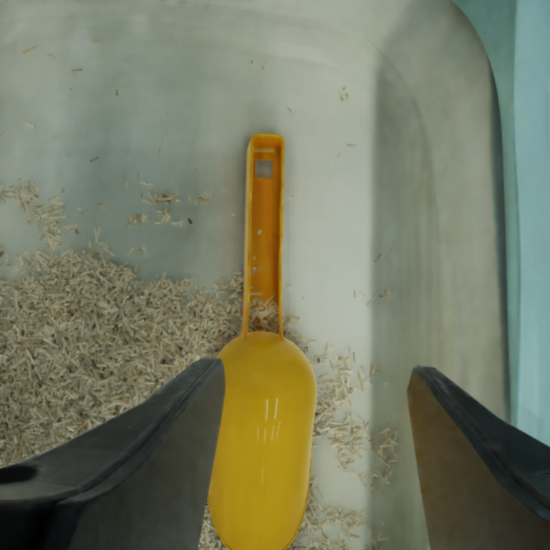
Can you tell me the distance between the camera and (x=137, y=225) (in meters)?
0.344

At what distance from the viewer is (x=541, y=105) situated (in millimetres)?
217

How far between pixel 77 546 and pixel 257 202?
0.299 meters

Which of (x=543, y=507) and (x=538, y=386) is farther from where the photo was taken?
(x=538, y=386)

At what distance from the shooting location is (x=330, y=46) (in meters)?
0.365

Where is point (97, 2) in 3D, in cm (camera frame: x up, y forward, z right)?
(15.9, 34.6, -10.4)

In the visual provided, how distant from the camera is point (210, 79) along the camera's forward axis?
361 mm

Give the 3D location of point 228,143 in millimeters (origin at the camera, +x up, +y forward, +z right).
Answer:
(79, 357, -28)

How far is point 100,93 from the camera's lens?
1.157 feet

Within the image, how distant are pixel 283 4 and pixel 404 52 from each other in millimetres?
76

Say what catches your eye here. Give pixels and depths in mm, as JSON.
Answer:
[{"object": "yellow litter scoop", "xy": [253, 412], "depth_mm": 291}]

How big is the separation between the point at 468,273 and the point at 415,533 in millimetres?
149

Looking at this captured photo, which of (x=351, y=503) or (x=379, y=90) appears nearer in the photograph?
(x=351, y=503)

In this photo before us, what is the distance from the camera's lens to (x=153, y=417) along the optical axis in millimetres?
102

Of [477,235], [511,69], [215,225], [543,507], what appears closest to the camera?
[543,507]

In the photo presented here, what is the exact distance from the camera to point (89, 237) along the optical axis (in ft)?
1.117

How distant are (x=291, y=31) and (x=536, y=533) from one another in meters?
0.342

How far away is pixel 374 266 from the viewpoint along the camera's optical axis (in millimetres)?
357
